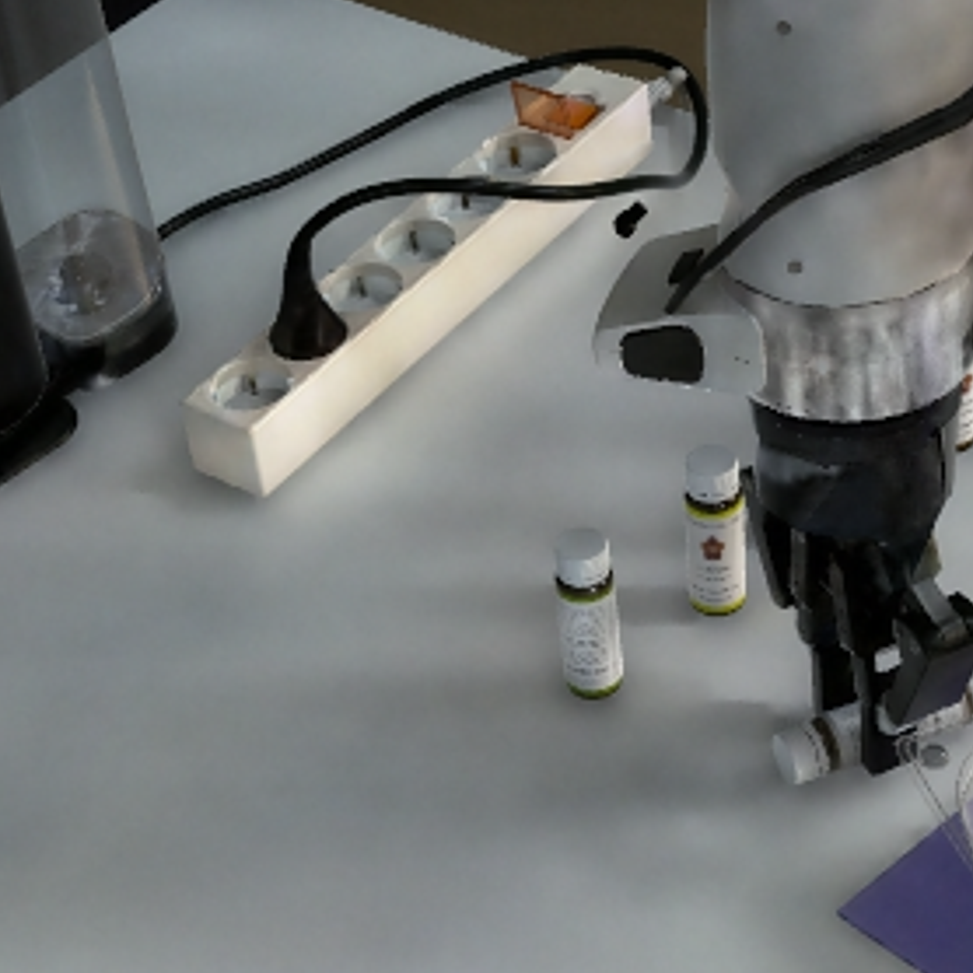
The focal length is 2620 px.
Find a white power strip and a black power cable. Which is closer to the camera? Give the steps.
White power strip: pixel (260, 442), depth ~ 119.7 cm
Black power cable: pixel (603, 54), depth ~ 141.4 cm
Comparison: 119.7 < 141.4
Answer: white power strip
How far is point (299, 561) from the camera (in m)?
1.182
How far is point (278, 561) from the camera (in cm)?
118.4
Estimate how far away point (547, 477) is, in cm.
119.7
